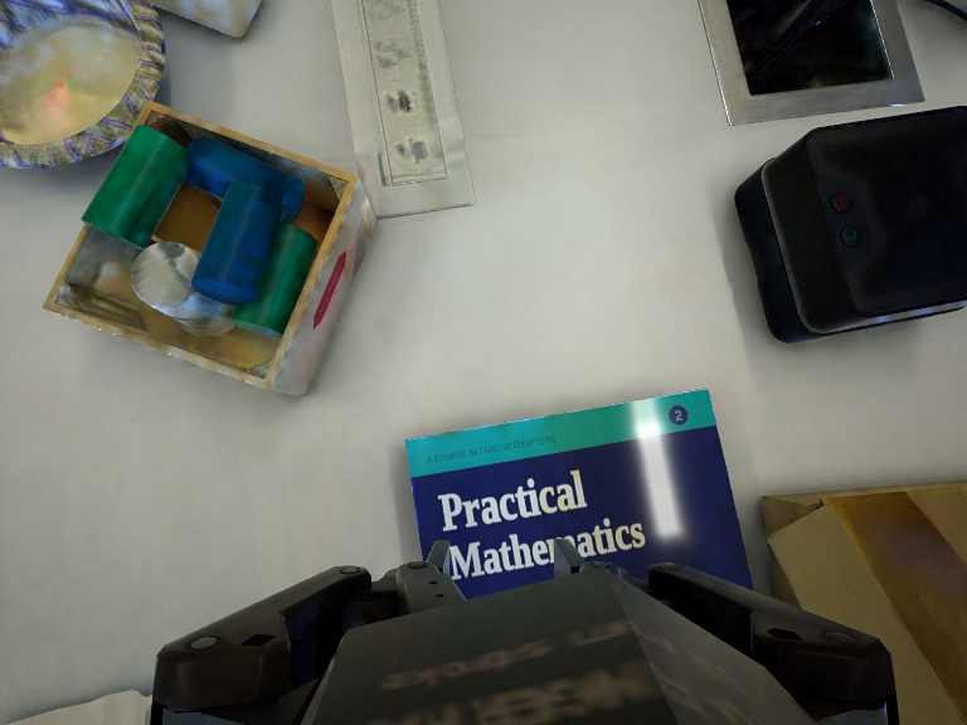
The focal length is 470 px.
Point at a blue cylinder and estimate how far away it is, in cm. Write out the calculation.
Pixel: (228, 263)
Edges: (217, 301), (263, 187)
Size in pixels = sqrt((263 - 217)^2 + (301 - 187)^2) = 123 px
Real size ≈ 6.6 cm
Depth = focal length * real size / size in pixels = 470 * 6.6 / 123 = 25.2 cm
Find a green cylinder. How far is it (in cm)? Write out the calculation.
Pixel: (136, 198)
Edges: (111, 236), (168, 137)
Size in pixels = sqrt((168 - 111)^2 + (236 - 137)^2) = 114 px
Real size ≈ 6.1 cm
Depth = focal length * real size / size in pixels = 470 * 6.1 / 114 = 25.1 cm
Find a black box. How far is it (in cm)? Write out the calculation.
Pixel: (874, 215)
Edges: (844, 123), (883, 325)
Size in pixels = sqrt((883 - 844)^2 + (325 - 123)^2) = 206 px
Real size ≈ 12.5 cm
Depth = focal length * real size / size in pixels = 470 * 12.5 / 206 = 28.5 cm
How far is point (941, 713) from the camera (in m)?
0.206
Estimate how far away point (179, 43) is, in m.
0.343
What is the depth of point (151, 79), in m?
0.298
